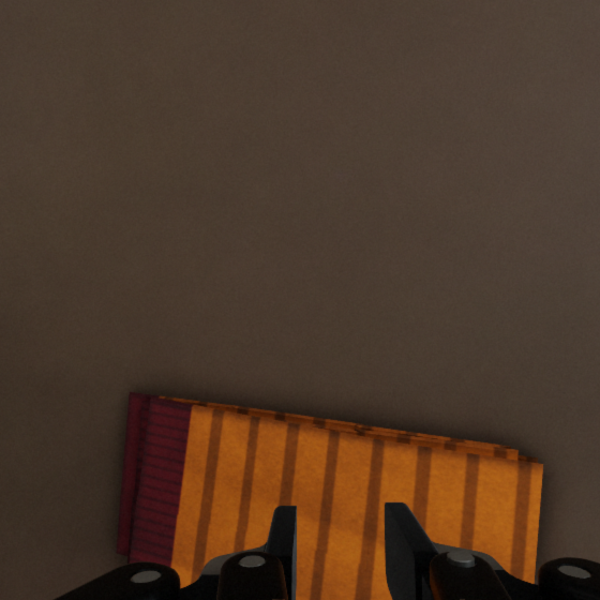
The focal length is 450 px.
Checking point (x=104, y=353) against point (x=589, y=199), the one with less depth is point (x=589, y=199).
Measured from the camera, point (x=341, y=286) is 29.1 cm away.
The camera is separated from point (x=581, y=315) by 25.0 cm.
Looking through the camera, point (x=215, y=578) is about 9.1 cm away.
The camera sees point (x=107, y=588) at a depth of 7.6 cm.
